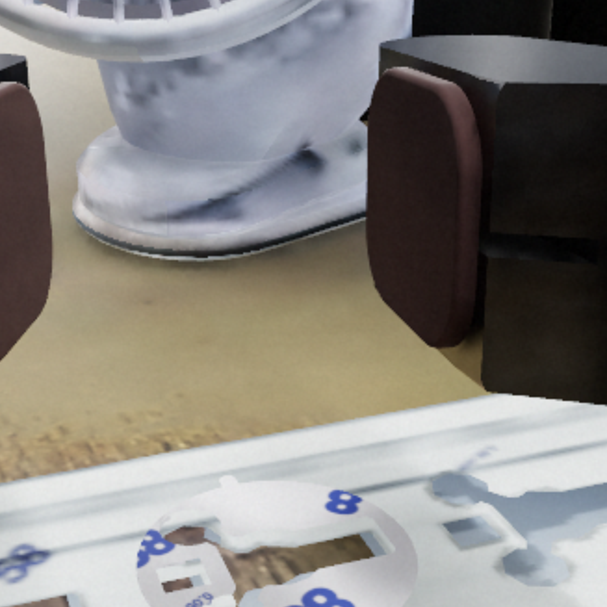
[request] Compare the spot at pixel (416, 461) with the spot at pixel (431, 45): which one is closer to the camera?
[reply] The spot at pixel (431, 45)
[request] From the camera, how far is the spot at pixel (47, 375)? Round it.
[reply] ~22 cm
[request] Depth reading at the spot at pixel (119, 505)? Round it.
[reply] ~17 cm
